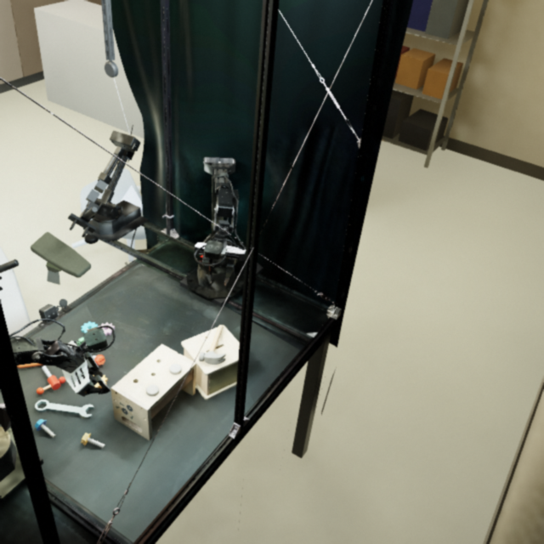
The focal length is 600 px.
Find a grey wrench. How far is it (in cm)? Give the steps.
Pixel: (61, 407)
Endpoints: (34, 406), (86, 411)
Apparent size = sqrt((86 - 34)**2 + (411 - 406)**2) = 52 px
Real size ~ 14.5 cm
Depth = focal length * real size / apparent size = 600 * 14.5 / 52 = 167.3 cm
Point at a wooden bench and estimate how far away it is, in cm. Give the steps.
Pixel: (130, 385)
Endpoints: (121, 423), (185, 357)
Apparent size = sqrt((185 - 121)**2 + (423 - 357)**2) = 92 px
Real size ~ 24.7 cm
Depth = focal length * real size / apparent size = 600 * 24.7 / 92 = 161.1 cm
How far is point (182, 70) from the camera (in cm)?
195.7
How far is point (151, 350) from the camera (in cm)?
188.4
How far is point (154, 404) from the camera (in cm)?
156.4
